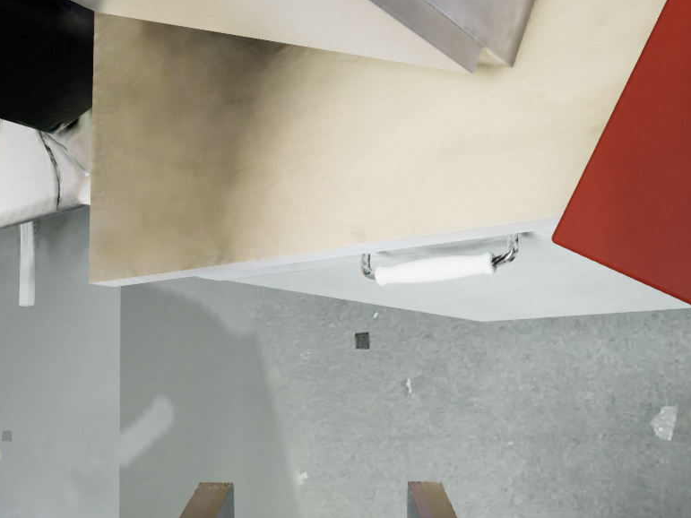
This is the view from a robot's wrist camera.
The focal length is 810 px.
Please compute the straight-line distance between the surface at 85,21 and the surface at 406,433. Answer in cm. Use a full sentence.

The direct distance between the surface at 85,21 and the surface at 406,433 works out to 94.9 cm.

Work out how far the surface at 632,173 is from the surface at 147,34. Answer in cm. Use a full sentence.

The distance separating the surface at 632,173 and the surface at 147,34 is roughly 47.2 cm.

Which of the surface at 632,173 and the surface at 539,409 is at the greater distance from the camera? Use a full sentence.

Of the surface at 632,173 and the surface at 539,409, the one sitting further away is the surface at 539,409.

